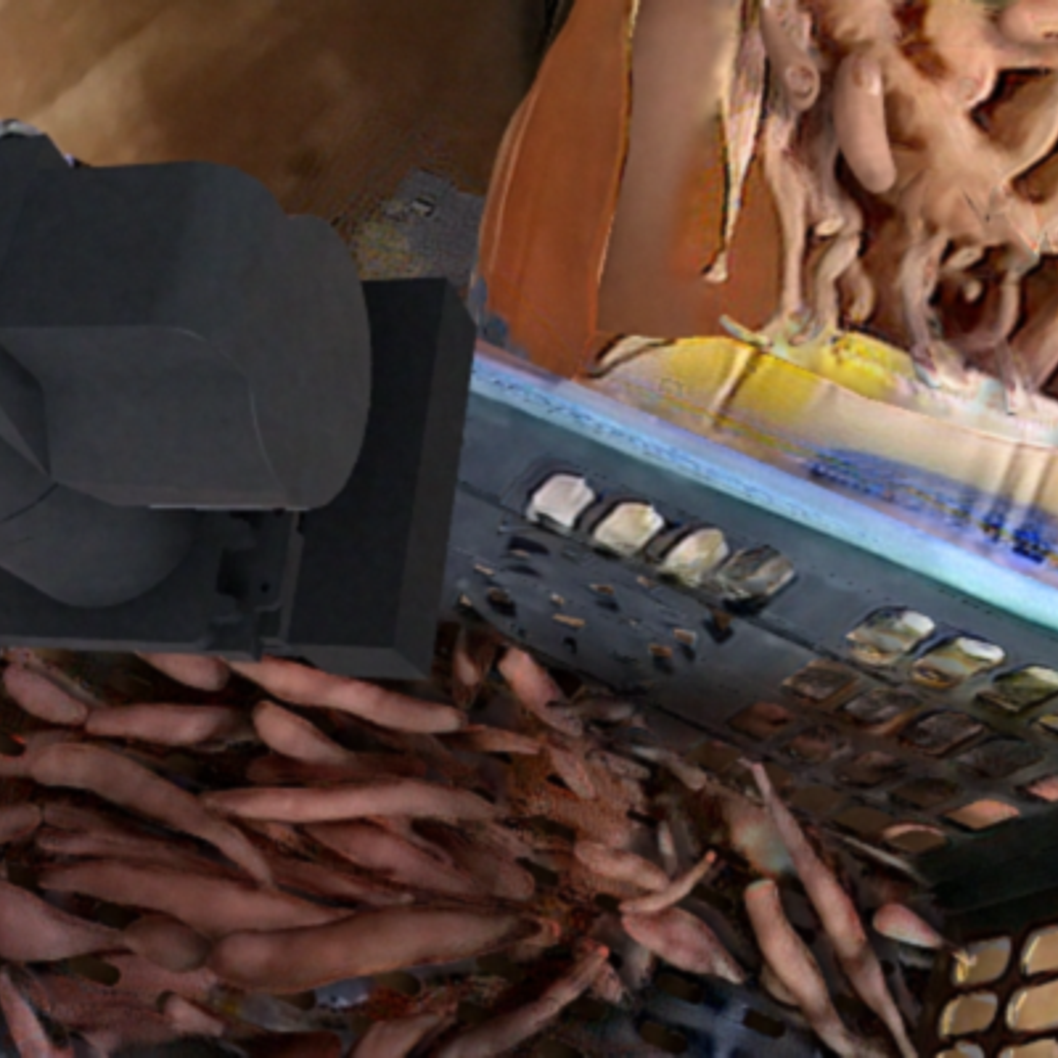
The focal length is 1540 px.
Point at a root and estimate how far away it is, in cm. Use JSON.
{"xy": [366, 956], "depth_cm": 59.3}
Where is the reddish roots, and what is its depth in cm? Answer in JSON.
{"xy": [40, 927], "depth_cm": 62.2}
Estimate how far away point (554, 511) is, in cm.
53.4
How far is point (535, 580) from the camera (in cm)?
59.5
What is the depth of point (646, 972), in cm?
68.9
